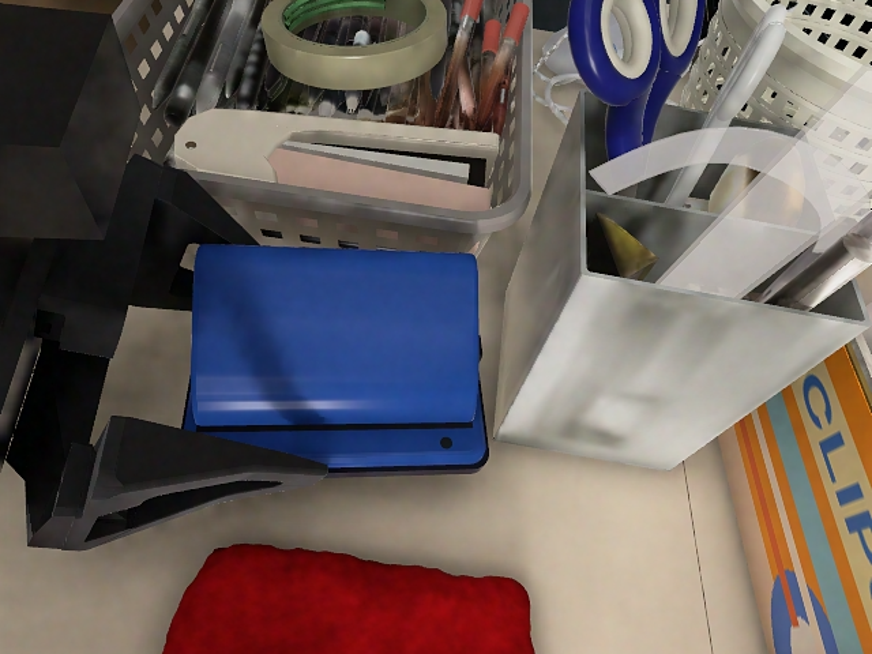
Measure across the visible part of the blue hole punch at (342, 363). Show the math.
Actual span: about 10.4 cm
Opposite edges: (191, 358), (479, 368)
Span in pixels = sqrt((479 - 191)^2 + (368 - 358)^2) = 288 px
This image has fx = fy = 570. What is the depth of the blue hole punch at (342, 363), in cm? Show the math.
Distance from the camera = focal length * actual span / span in pixels = 570 * 10.4 / 288 = 20.6 cm
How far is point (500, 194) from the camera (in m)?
0.361
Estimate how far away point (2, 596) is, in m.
0.213
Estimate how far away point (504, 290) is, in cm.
31.9
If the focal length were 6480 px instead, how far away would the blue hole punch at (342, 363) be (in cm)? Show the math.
Distance from the camera = focal length * actual span / span in pixels = 6480 * 10.4 / 288 = 234.0 cm
